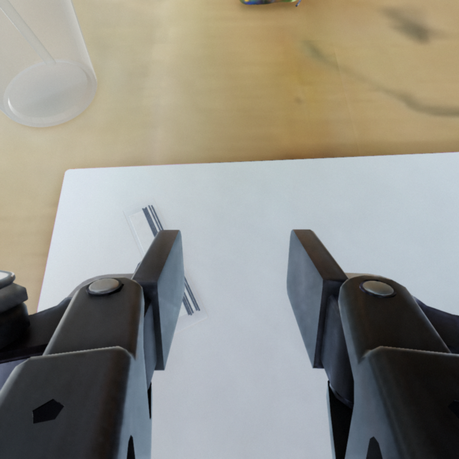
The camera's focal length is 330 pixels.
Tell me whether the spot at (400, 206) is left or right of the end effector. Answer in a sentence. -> Horizontally, the spot at (400, 206) is offset from the gripper to the right.
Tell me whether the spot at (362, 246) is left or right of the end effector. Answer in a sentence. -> Horizontally, the spot at (362, 246) is offset from the gripper to the right.
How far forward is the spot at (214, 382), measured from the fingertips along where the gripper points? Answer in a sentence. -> The forward offset of the spot at (214, 382) from the gripper's fingertips along the approach axis is 1.1 centimetres.
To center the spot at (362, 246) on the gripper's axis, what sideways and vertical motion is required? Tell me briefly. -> Shift 6.2 centimetres right and 1.6 centimetres down.
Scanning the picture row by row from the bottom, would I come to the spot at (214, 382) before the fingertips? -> Yes.
